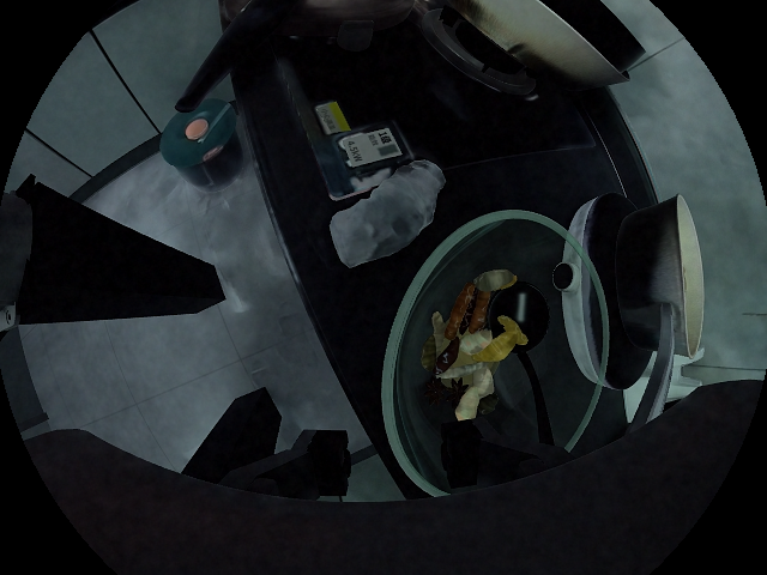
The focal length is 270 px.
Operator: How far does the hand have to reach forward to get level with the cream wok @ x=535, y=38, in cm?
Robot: Roughly 5.6 cm.
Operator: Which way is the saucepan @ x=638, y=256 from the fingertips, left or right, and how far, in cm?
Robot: Approximately 25.4 cm right.
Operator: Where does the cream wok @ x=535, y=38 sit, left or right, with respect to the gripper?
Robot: Right for the cream wok @ x=535, y=38.
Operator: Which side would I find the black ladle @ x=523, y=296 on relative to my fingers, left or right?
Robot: Right.
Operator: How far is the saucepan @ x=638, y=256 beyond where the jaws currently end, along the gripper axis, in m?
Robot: Approximately 0.098 m.
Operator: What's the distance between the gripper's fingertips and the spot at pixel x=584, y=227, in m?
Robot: I estimate 0.292 m.
